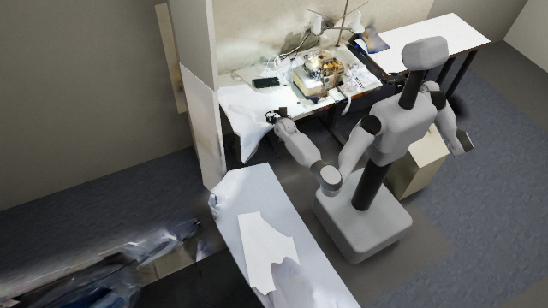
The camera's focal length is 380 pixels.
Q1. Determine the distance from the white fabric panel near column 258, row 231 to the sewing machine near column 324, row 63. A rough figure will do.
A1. 1.1 m

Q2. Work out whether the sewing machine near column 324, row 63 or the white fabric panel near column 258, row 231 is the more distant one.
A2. The sewing machine

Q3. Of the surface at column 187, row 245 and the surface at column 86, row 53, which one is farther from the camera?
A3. The surface at column 187, row 245

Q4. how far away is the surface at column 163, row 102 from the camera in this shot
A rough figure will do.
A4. 2.6 m

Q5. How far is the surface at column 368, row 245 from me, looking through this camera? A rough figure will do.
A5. 2.3 m

